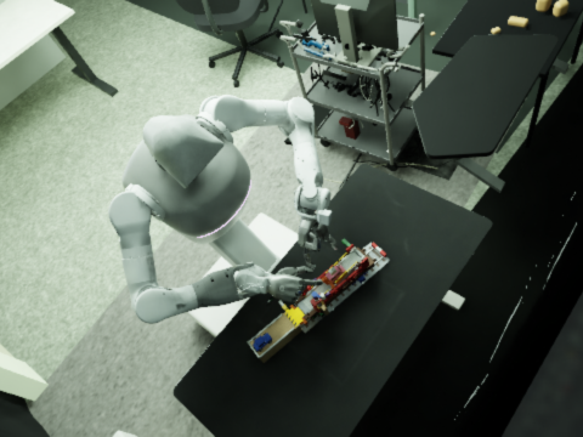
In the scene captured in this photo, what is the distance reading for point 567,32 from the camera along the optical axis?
211.3 cm

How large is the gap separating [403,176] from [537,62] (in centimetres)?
94.0

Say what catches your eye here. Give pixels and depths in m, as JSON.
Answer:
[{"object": "long wooden ramp", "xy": [282, 333], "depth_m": 1.655}, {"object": "tower truss", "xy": [352, 276], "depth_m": 1.679}]

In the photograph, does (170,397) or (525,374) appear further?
(170,397)

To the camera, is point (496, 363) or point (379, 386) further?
point (496, 363)

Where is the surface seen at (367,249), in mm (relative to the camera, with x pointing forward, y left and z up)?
(1804, -292, -119)

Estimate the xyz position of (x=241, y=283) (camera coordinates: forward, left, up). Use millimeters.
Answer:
(1523, 162, -209)

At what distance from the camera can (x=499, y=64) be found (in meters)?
2.106

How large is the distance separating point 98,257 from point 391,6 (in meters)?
2.254

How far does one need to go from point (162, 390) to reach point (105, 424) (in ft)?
1.063

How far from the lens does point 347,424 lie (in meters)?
1.492

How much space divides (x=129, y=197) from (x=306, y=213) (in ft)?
1.840

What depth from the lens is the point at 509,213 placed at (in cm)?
247.1

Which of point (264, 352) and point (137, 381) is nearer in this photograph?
point (264, 352)

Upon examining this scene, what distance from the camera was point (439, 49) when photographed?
225.8 centimetres

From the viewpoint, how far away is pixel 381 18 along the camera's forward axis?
2.007m

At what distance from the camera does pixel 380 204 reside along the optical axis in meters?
1.905

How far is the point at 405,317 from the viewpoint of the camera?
1631mm
